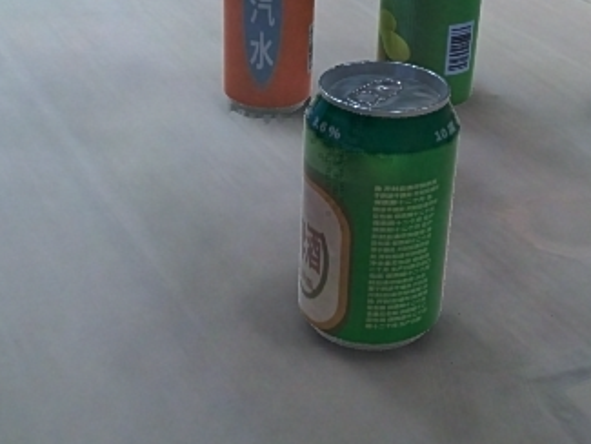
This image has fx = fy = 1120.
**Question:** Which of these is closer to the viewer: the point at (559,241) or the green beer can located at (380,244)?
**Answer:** The green beer can located at (380,244)

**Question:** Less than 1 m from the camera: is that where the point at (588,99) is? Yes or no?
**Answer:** Yes

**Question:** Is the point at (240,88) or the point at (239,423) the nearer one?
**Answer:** The point at (239,423)

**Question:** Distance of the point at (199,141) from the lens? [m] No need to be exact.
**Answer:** About 0.68 m

